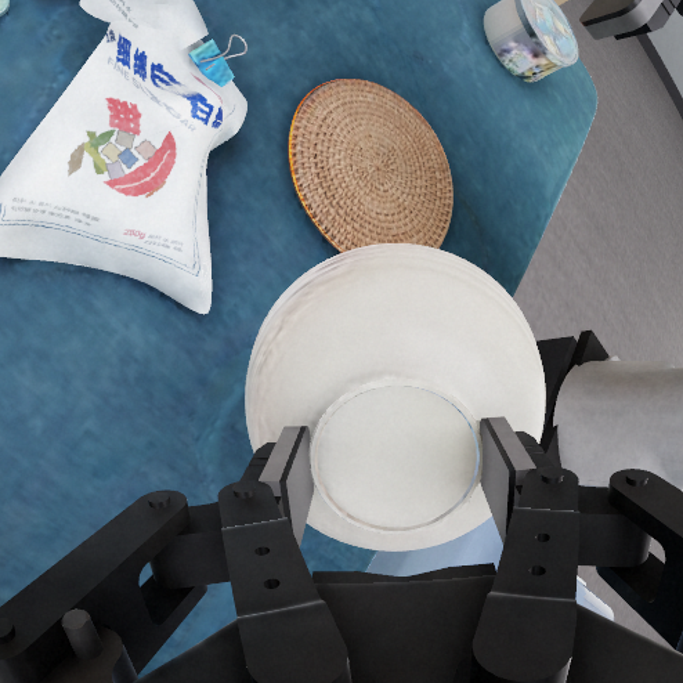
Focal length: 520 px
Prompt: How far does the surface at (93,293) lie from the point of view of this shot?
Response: 27.0 cm

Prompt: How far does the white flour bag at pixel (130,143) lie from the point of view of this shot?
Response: 23.4 cm

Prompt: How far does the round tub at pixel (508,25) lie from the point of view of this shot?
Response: 45.9 cm

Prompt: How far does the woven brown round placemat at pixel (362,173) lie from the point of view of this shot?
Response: 37.0 cm

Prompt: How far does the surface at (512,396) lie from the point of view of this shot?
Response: 15.3 cm

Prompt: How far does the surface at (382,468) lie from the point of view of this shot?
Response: 15.0 cm

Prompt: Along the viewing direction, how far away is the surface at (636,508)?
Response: 8.8 cm

